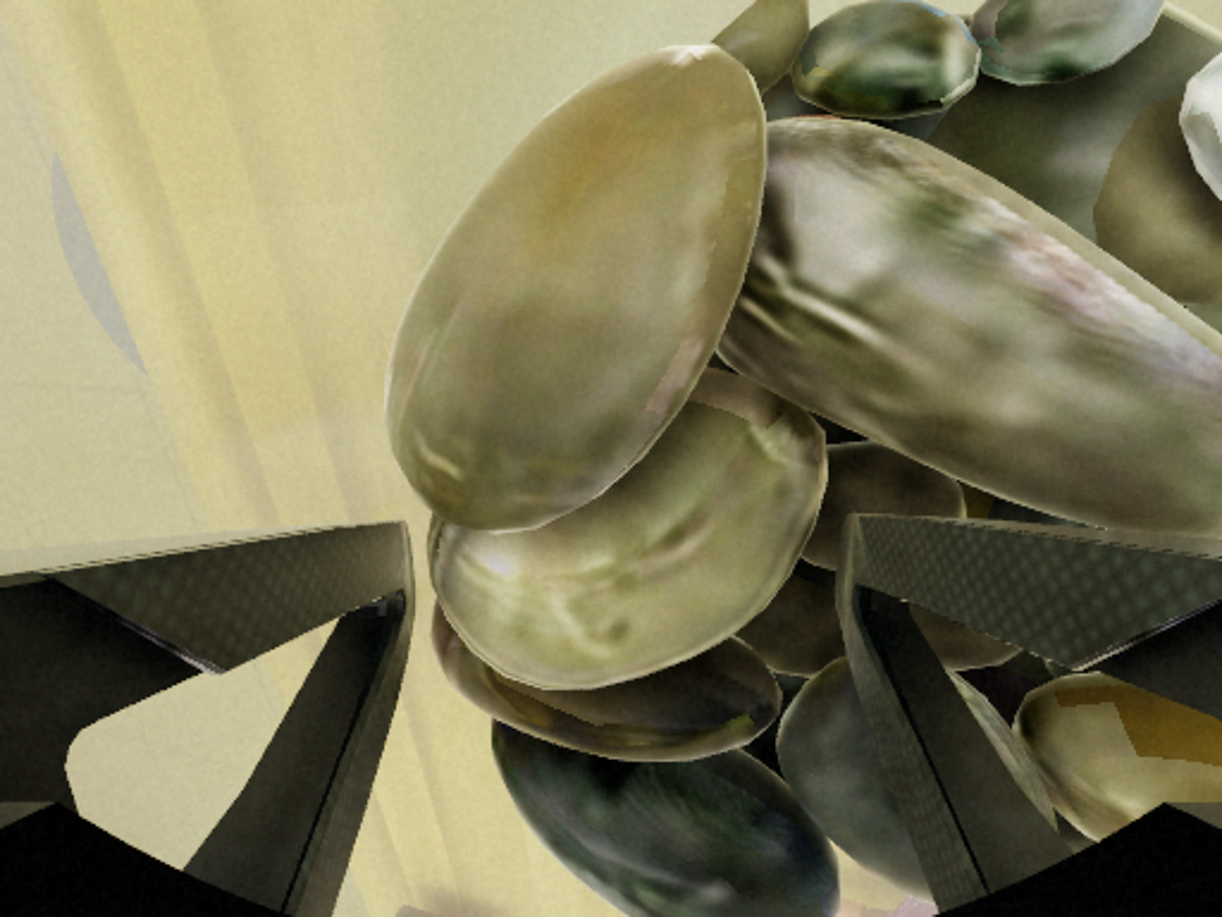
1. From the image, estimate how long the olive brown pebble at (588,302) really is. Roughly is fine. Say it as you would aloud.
six centimetres
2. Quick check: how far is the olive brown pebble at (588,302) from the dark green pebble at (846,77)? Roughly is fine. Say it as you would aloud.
five centimetres
